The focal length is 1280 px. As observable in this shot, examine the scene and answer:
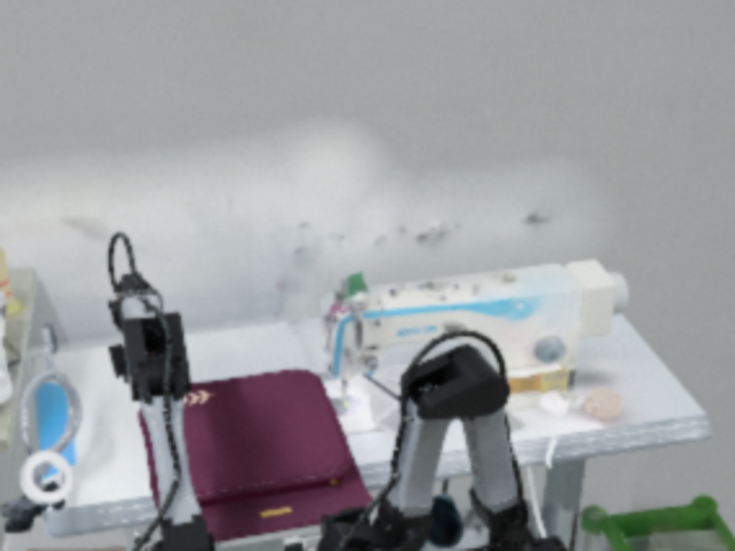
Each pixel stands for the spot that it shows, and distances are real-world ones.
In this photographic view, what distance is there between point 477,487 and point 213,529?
0.441 m

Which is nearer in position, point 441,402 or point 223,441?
point 441,402

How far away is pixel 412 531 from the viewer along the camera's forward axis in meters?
1.855

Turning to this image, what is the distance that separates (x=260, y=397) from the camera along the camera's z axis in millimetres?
2285

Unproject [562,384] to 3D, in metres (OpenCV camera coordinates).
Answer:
(0.362, 0.206, 2.437)

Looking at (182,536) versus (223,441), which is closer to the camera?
(182,536)

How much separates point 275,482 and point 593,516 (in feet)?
2.816

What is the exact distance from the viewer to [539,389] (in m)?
2.429

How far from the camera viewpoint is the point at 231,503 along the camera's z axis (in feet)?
6.982

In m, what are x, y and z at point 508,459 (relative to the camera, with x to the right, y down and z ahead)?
(0.204, 0.269, 1.883)

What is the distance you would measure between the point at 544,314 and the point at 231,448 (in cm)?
62.4

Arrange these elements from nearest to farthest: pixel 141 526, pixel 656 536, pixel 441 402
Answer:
pixel 441 402 → pixel 141 526 → pixel 656 536

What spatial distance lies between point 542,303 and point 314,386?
435 mm

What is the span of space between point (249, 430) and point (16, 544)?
0.490 m

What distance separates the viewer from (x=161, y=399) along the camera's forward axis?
1.899 metres

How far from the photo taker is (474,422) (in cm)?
181.4

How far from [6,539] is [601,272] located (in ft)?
3.899

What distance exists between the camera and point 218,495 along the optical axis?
6.902 ft

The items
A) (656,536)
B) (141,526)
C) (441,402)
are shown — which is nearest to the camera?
(441,402)

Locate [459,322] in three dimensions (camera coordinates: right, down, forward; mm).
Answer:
(161, 85, 2310)

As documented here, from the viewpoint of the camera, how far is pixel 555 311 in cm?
236.8

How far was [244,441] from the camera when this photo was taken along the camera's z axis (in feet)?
7.184

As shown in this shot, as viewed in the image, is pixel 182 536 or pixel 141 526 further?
pixel 141 526
